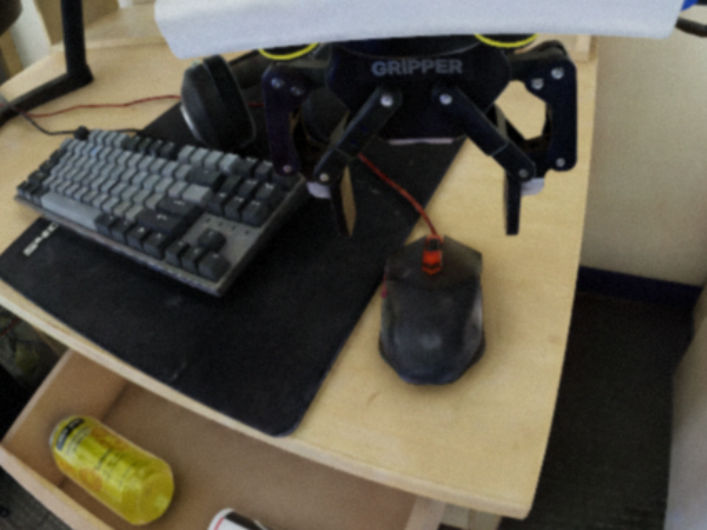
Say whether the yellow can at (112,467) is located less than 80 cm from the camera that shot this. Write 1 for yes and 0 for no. 1
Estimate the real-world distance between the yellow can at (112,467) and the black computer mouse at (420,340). Roughly 30 cm.
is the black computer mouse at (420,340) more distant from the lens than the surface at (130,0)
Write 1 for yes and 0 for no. 0
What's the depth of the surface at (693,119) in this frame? Estimated at 81 cm.
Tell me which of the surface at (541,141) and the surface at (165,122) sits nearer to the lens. Pretty sure it's the surface at (541,141).
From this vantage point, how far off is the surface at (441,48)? That's 17 cm.
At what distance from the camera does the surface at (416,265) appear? The camera is 32 cm from the surface at (416,265).
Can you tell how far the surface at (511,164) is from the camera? Close to 23 cm.
